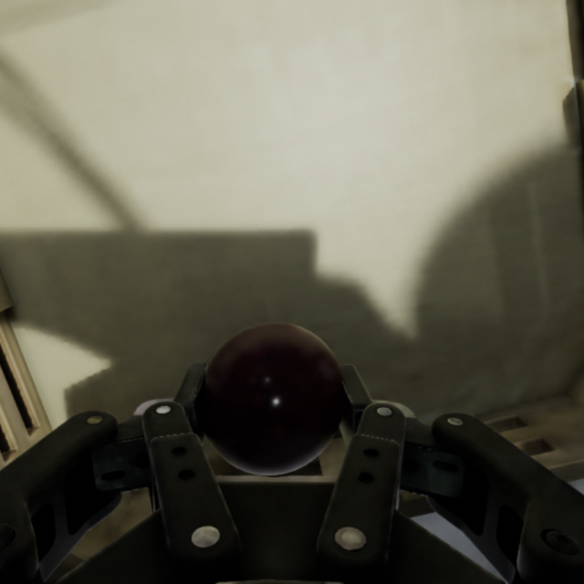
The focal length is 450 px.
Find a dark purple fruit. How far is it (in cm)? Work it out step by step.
Location: (255, 390)
Endpoints: (273, 322), (273, 475)
Size in the image = 475 - 322 = 153 px
True size ≈ 5.1 cm
Distance = focal length × true size / size in the image = 450 × 5.1 / 153 = 15.0 cm
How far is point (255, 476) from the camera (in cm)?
10.7
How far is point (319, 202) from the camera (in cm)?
20.6
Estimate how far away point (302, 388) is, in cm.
14.2
